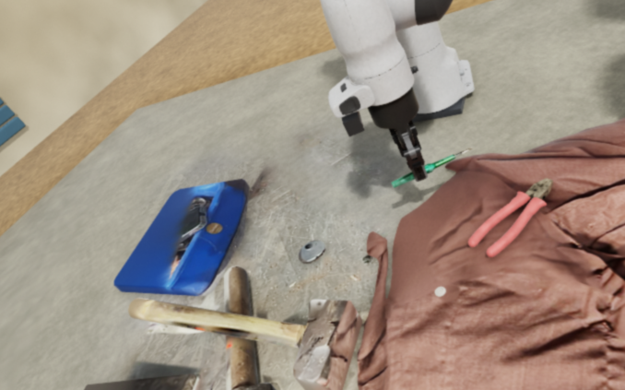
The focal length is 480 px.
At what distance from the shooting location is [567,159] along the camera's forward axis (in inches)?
29.02

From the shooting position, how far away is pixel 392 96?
0.667 meters

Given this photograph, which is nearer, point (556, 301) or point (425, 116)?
point (556, 301)

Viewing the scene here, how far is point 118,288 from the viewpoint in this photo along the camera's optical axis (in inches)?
45.59

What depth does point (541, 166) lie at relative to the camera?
2.454ft

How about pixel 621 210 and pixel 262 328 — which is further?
pixel 262 328

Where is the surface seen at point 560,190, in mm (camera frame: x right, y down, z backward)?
(378, -7, -695)

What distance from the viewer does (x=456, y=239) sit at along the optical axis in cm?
72.9

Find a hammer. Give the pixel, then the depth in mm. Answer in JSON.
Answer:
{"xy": [341, 332], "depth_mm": 696}

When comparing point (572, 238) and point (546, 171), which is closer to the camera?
point (572, 238)

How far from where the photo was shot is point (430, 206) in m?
0.852

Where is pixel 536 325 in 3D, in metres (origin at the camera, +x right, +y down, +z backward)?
(0.273, 0.157, -0.567)

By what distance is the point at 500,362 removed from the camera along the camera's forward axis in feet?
1.826

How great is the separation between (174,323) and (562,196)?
2.182ft

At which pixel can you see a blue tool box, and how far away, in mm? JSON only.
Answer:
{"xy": [166, 263], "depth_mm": 1122}

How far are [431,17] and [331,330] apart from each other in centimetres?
47.6

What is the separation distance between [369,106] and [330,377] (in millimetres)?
381

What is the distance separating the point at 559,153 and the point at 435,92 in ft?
1.212

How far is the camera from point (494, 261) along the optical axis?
2.168 ft

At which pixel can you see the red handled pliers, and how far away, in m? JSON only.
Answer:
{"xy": [534, 191], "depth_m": 0.701}
